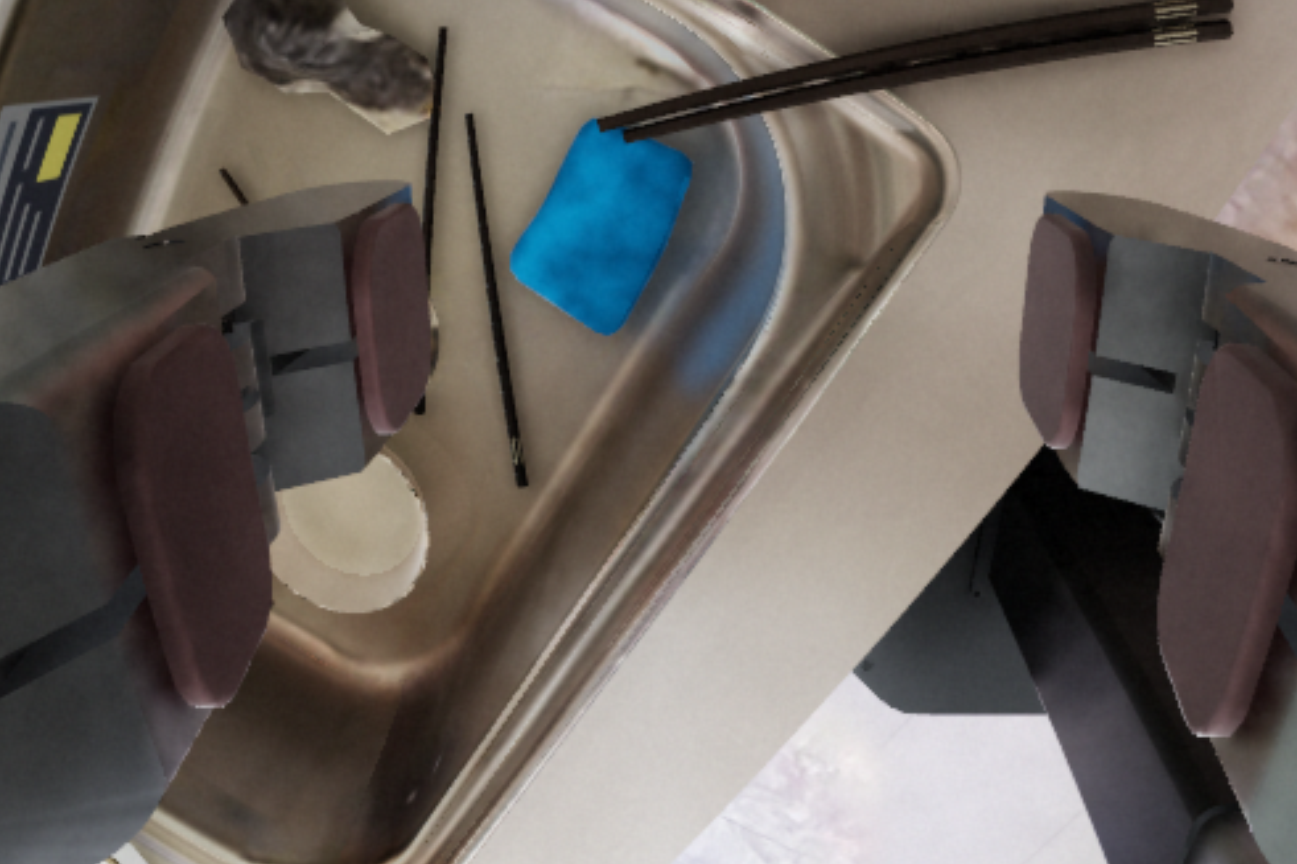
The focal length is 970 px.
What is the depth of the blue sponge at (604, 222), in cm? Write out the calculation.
Actual size ≈ 7.3 cm
Opposite edges: (549, 192), (662, 255)
Apparent size = √((662 - 549)² + (255 - 192)²) = 129 px
Depth = focal length · actual size / apparent size = 970 · 7.3 / 129 = 54.9 cm
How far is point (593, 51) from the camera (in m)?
0.51
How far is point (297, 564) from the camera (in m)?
0.59
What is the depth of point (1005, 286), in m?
0.35
